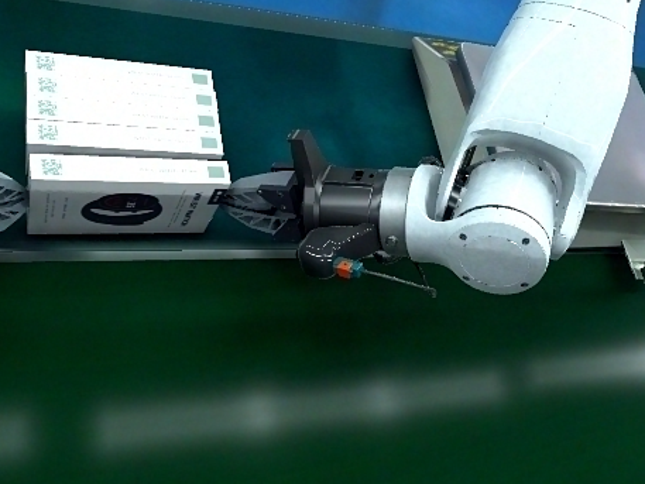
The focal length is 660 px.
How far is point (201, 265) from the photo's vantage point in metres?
0.657

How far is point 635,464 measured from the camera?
2.472 ft

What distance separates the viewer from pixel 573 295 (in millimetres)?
833

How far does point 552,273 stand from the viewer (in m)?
0.836

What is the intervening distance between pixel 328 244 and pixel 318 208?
0.137ft

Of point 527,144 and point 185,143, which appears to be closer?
point 527,144

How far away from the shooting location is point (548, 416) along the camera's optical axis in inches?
29.00

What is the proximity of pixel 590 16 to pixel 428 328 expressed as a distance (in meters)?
0.363

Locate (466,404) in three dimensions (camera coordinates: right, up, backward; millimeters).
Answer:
(153, -173, -703)

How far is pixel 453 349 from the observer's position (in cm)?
72.8

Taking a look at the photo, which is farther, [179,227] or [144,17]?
[144,17]

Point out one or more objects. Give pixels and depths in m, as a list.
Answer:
- white watch box (130, 208): 0.590 m

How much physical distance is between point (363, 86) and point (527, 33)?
1.221 ft

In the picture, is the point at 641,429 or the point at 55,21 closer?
the point at 55,21

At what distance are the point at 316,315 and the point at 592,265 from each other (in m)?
0.407

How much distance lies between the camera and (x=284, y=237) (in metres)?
0.606

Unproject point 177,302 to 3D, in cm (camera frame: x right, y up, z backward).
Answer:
(-13.8, -5.8, -63.1)

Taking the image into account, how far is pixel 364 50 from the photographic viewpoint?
88.0 centimetres
